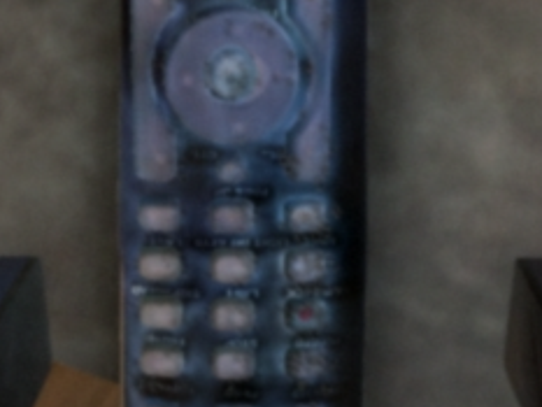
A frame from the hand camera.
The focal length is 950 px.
<question>Report the depth value at point (168,343).</question>
<answer>About 18.6 cm.</answer>
<question>Looking at this photo, what's the depth of point (508,254)?</question>
<answer>About 20.4 cm.</answer>
<question>At what distance from the camera does point (56,191) appear?</question>
<answer>About 20.3 cm.</answer>
<question>please estimate depth for point (431,403)</question>
<answer>About 20.7 cm.</answer>
<question>Give me the range from the camera to point (266,252).</question>
<answer>About 18.2 cm.</answer>
<question>How far apart are point (461,140) and point (168,343) in real space, point to point?</question>
<answer>About 7.5 cm.</answer>
